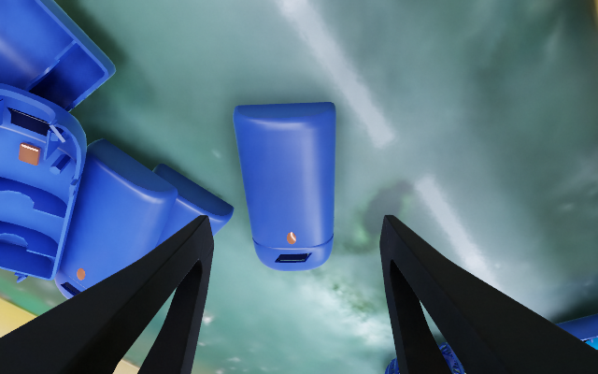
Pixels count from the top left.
Q: lateral offset of the blue cover at pixel (291, 228) from the end effector's fingertips. (in metres)
Answer: Something like 0.003 metres to the left.
Would you say the point at (26, 100) is left or right of the gripper?
Answer: It's left for the point at (26, 100).
From the tips of the fingers, how far forward along the approach axis is the blue cover at pixel (291, 228) in metres?
Answer: Looks like 0.033 metres.
teleop check: sideways distance from claw to the point at (21, 268) in metres?
Answer: 0.128 metres to the left, more or less.
Is the gripper going to be short of the point at (19, 211) even after moving 0.045 metres in the direction it points? Return a boolean.
Answer: false
quick check: the point at (19, 211) left or right of the tool tip
Answer: Left for the point at (19, 211).
how far forward must the claw go to be level with the point at (26, 100)
(in metres)
Answer: Close to 0.023 metres.
